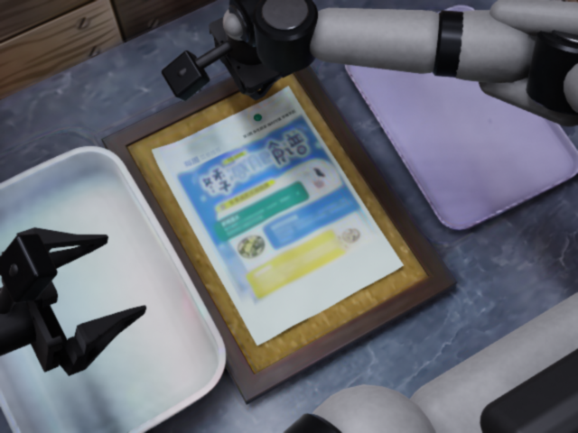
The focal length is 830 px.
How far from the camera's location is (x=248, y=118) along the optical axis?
3.704ft

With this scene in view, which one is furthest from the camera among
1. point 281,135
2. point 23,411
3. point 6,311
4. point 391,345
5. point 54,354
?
point 281,135

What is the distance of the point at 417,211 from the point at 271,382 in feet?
0.979

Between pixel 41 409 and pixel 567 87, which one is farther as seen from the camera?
pixel 41 409

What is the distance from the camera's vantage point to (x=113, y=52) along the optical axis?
1189 mm

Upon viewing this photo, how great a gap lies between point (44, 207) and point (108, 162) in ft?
0.354

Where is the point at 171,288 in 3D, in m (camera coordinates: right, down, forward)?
(-0.147, 0.090, 1.042)

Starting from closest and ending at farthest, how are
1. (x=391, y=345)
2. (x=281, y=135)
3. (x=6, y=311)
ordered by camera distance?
(x=6, y=311), (x=391, y=345), (x=281, y=135)

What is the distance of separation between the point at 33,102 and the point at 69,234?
0.441m

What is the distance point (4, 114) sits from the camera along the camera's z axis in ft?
3.777

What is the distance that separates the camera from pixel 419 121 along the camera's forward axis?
3.749 feet

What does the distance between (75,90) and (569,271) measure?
70.8cm

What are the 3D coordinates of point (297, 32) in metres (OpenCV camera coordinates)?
(0.008, -0.178, 0.803)

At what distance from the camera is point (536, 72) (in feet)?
2.538

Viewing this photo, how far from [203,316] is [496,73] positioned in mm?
424

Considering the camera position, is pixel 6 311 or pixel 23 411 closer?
pixel 6 311

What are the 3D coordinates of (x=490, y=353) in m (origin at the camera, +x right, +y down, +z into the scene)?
(0.141, 0.095, 0.582)

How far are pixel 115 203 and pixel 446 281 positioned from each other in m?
0.438

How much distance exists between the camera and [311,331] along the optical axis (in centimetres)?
102.0

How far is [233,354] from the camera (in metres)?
1.004

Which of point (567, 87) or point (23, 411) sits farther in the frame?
point (23, 411)

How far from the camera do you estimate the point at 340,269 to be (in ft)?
3.442

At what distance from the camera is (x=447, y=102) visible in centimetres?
115.4
